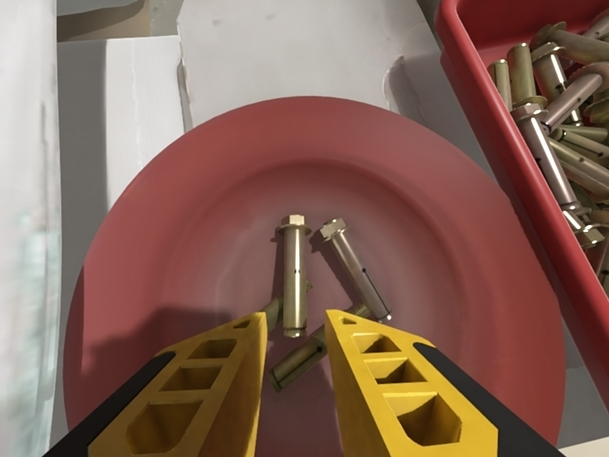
more distant: the metal bolt near (295, 245) or the surface at (64, 235): the surface at (64, 235)
closer: the surface at (542, 37) or the surface at (326, 451): the surface at (326, 451)
the surface at (49, 151)/the surface at (283, 396) closer to camera: the surface at (49, 151)
